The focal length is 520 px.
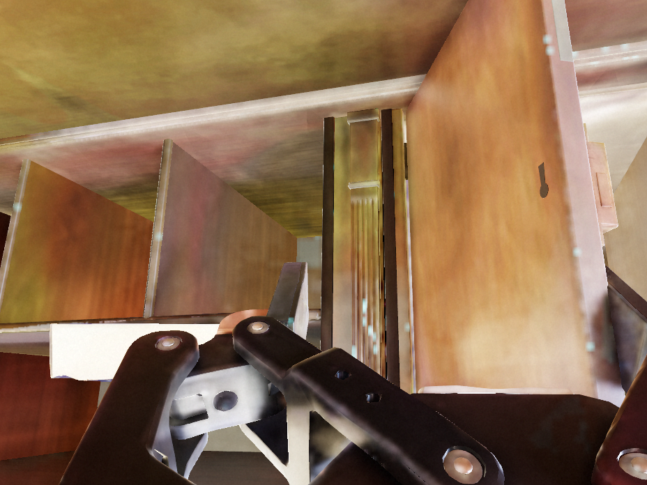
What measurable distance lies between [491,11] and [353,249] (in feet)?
0.485

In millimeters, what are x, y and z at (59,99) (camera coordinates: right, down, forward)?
(-164, -89, 332)

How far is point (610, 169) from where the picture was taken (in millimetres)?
389

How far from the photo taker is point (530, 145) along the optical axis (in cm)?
16.7

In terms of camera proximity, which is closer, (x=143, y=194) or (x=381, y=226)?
(x=381, y=226)

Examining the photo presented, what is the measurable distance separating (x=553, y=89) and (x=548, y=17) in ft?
0.090

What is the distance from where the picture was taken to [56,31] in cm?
26.9

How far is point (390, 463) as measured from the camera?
0.257ft

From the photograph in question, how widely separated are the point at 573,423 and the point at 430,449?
3.1 cm

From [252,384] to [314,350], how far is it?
0.018 m

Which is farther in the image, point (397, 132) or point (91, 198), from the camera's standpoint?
point (91, 198)

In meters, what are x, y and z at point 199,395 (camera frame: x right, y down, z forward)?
(-0.027, 0.033, 0.115)

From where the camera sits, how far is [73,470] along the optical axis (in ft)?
0.265

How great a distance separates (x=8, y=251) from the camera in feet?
1.256

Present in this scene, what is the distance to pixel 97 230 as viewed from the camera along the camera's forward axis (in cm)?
46.7

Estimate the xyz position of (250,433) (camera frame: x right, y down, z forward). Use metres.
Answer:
(-0.016, 0.044, 0.120)

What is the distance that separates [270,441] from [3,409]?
19.71 inches

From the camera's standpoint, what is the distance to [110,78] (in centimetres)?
30.7

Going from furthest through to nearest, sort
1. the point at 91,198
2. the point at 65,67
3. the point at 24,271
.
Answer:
the point at 91,198, the point at 24,271, the point at 65,67

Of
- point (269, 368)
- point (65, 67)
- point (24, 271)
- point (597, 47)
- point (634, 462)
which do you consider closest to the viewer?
point (634, 462)

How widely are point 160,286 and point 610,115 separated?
1.010 ft

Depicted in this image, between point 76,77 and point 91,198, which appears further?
point 91,198

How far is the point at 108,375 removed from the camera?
0.299 metres
